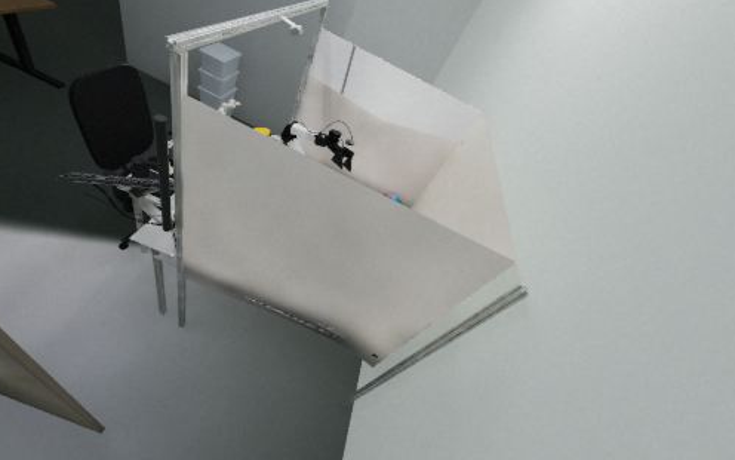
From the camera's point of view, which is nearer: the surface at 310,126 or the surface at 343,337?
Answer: the surface at 343,337
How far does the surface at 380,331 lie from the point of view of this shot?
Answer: 139 cm
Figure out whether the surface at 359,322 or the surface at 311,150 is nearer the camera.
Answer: the surface at 359,322
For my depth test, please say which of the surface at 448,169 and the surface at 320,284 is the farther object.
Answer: the surface at 448,169
